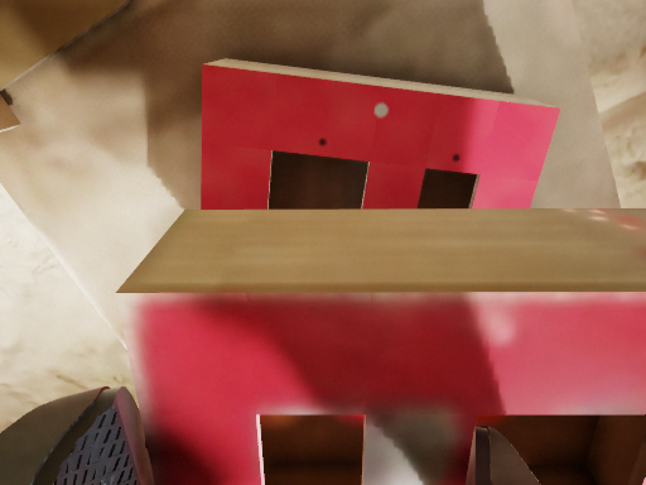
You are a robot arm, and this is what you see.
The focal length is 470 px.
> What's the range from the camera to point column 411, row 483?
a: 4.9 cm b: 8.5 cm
b: 8.5 cm
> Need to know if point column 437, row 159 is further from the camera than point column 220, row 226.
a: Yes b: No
a: Yes
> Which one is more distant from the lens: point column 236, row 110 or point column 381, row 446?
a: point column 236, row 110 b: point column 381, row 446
a: point column 236, row 110
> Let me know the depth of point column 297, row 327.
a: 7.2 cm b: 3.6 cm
a: 7.2 cm
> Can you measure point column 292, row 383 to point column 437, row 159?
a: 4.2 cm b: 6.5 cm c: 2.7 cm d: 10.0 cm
d: 10.0 cm
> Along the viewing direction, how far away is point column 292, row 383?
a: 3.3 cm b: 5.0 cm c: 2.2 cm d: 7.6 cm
d: 7.6 cm
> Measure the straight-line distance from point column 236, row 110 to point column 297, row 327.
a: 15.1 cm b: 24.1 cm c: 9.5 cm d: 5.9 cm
c: 9.5 cm
